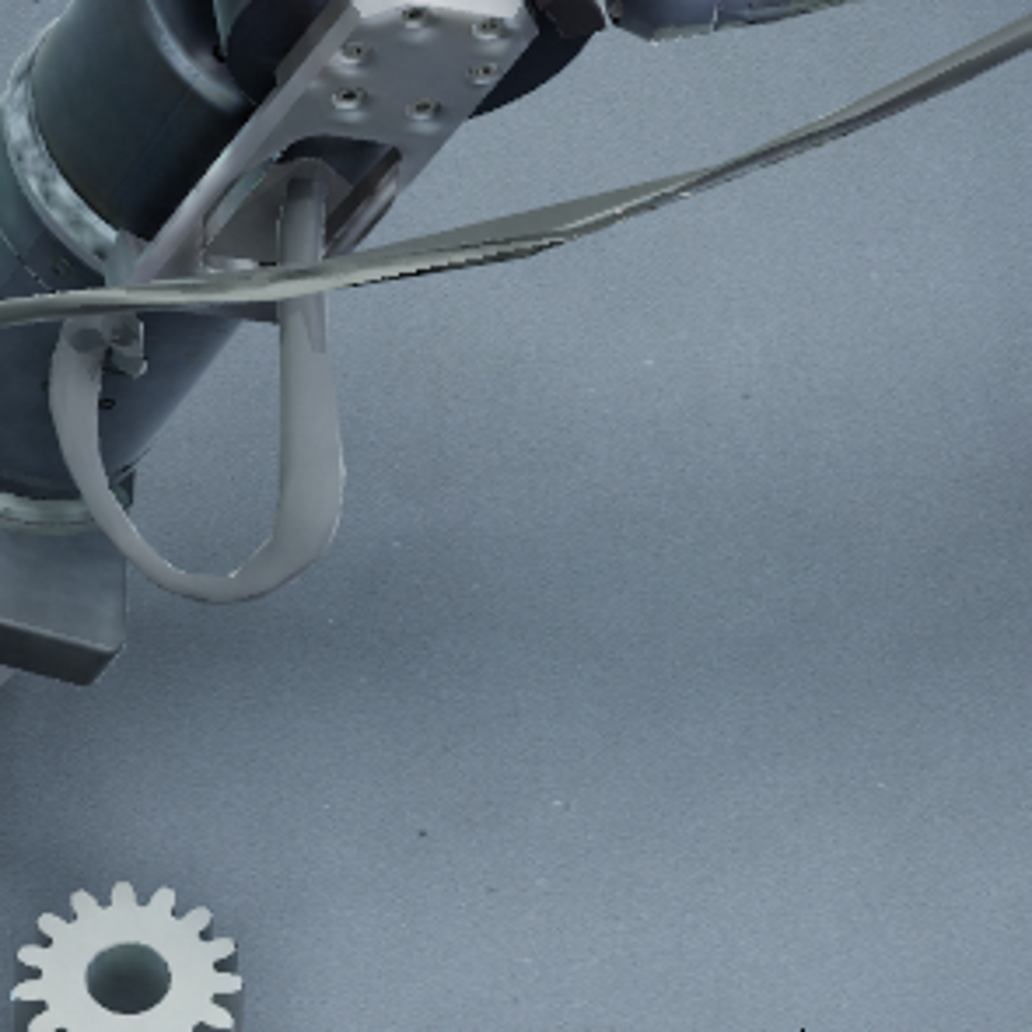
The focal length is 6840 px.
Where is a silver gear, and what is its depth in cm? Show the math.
Pixel: (162, 984)
Edges: (13, 1014), (244, 1014)
Size in pixels = 244 - 13 = 231 px
True size ≈ 4.2 cm
Distance from the camera = focal length × true size / size in pixels = 6840 × 4.2 / 231 = 124.4 cm
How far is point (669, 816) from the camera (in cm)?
129.4
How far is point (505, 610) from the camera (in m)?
1.322
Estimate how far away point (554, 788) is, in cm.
129.8
